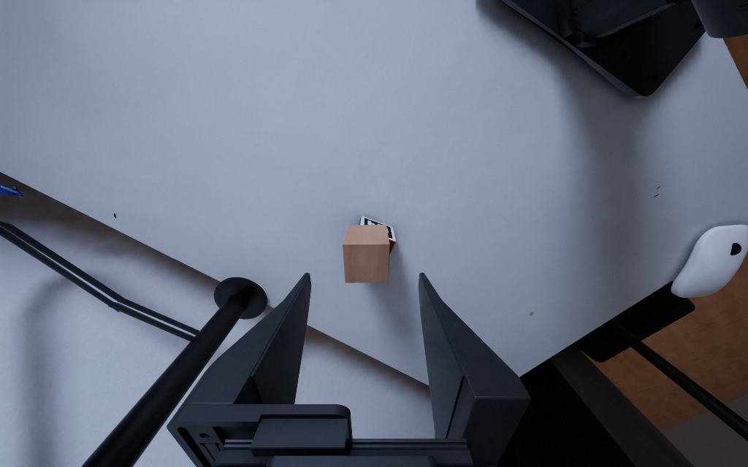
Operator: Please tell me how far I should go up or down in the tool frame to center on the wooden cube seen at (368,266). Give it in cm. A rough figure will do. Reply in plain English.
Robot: You'd move 1 centimetre down.
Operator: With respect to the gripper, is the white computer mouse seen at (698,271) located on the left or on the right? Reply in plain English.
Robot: Hmm, right.
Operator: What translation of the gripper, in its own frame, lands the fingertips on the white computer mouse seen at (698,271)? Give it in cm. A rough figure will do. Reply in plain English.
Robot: Move 42 centimetres to the right, 7 centimetres down and 11 centimetres forward.
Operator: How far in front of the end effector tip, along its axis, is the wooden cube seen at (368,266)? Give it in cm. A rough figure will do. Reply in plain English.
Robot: Estimated 3 centimetres.
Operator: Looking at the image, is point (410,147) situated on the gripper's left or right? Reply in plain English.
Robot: My answer: right.
